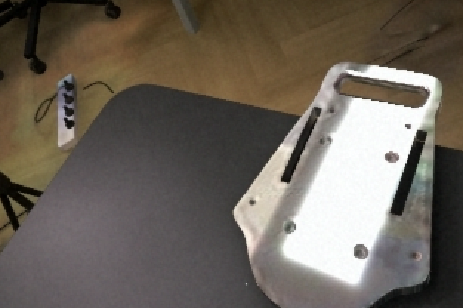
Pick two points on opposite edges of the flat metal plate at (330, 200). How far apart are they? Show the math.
True size ≈ 17.3 cm
Opposite edges: (250, 187), (431, 200)
Size in the image = √((431 − 250)² + (200 − 187)²) = 181 px
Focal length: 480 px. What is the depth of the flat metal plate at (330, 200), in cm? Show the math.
Depth = focal length × true size ÷ size in the image = 480 × 17.3 ÷ 181 = 45.9 cm
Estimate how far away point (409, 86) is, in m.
0.514
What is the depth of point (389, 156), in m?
0.472
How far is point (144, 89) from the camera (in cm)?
64.3
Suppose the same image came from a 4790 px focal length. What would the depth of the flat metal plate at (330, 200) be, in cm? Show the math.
Depth = focal length × true size ÷ size in the image = 4790 × 17.3 ÷ 181 = 457.8 cm
